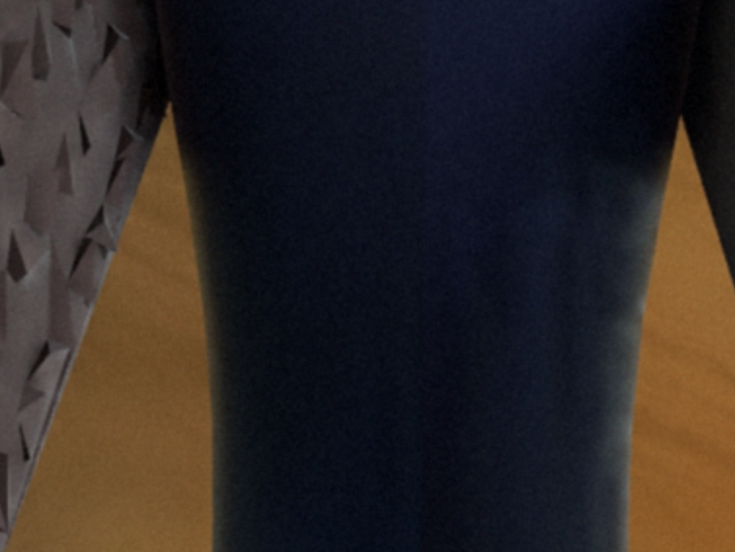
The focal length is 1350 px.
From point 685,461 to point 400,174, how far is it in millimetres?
129

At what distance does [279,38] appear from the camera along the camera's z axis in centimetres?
7.1

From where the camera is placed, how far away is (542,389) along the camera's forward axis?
7.9 centimetres

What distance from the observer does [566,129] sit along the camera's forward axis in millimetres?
73

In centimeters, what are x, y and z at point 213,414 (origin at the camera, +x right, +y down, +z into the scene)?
(-1.0, 0.9, 8.8)

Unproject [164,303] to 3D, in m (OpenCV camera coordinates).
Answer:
(-0.027, 0.004, 0.183)

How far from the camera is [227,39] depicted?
7.3cm

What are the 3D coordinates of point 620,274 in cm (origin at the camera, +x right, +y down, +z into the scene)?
(1.5, 0.0, 7.9)

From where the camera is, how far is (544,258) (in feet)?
0.247

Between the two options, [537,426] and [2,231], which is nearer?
[2,231]

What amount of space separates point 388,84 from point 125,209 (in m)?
0.018

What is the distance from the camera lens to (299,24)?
7.1 centimetres

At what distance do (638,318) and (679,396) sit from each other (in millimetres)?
106

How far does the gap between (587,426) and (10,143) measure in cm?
4.1

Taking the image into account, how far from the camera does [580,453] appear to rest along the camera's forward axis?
8.1 cm

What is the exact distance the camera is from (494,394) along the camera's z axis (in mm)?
78

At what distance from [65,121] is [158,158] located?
0.367 ft

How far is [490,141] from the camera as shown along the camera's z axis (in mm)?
72
